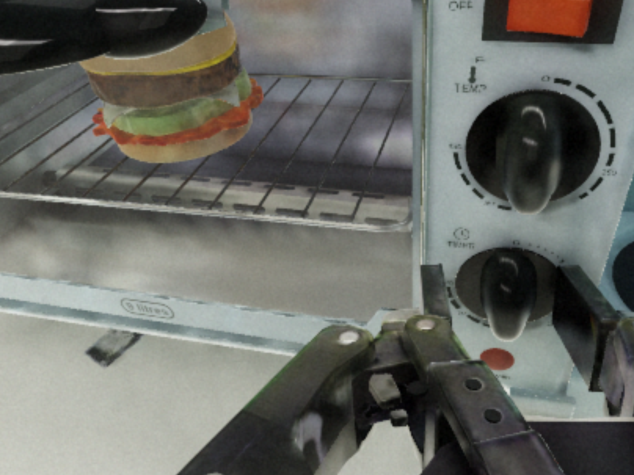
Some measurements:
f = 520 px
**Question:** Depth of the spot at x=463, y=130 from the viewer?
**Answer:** Approx. 141 mm

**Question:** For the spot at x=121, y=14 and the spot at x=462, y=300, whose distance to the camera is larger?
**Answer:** The spot at x=462, y=300

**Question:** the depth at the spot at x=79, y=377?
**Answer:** Approx. 285 mm

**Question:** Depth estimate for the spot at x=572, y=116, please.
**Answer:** Approx. 127 mm

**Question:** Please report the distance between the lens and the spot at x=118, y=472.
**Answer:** Approx. 241 mm

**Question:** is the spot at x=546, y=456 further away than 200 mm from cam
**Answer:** No

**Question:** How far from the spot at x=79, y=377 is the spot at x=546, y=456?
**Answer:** Approx. 261 mm

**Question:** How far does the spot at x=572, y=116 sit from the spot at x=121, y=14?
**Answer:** Approx. 116 mm

